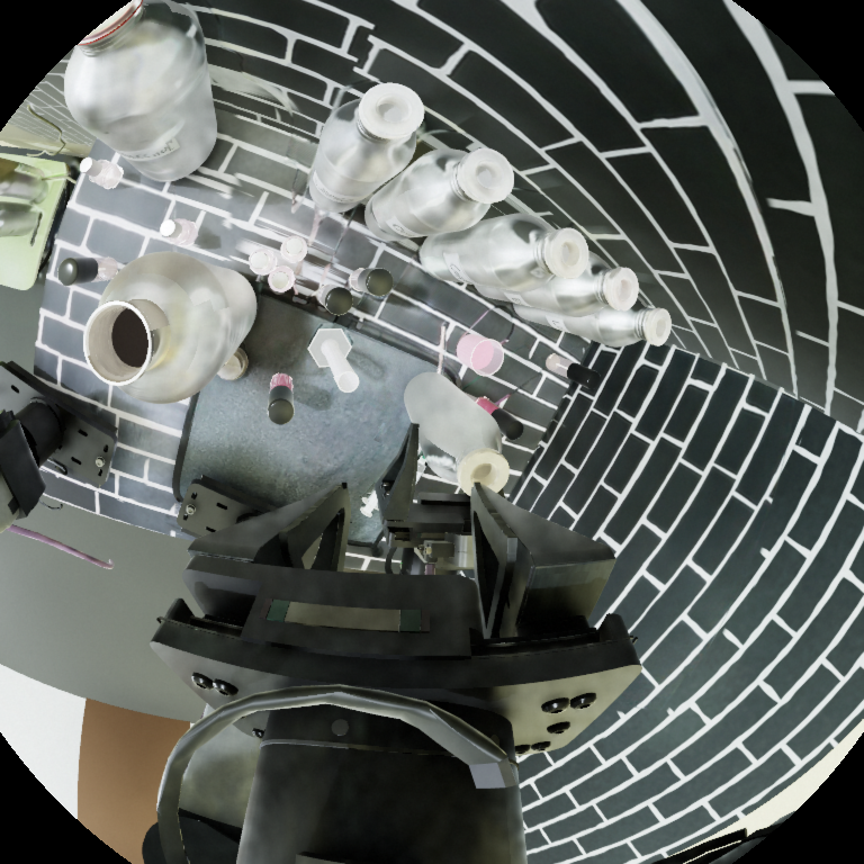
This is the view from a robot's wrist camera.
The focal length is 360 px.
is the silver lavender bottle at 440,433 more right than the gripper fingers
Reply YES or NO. YES
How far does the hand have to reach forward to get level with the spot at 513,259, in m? Something like 0.131m.
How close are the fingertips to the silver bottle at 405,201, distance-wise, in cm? Looks like 19.5cm.
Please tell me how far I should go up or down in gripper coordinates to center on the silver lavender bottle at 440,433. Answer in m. You'd move 0.025m down.
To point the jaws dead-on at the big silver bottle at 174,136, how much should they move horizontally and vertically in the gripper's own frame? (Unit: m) The sideways and vertical offset from the gripper's axis to the big silver bottle at 174,136 is 0.175m to the left and 0.215m up.
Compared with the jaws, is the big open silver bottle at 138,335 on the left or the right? I'm going with left.
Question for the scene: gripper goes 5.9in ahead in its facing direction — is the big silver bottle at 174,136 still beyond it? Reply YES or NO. NO
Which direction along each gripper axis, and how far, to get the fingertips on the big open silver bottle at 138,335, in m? It's 0.203m to the left, 0.067m up and 0.082m forward.
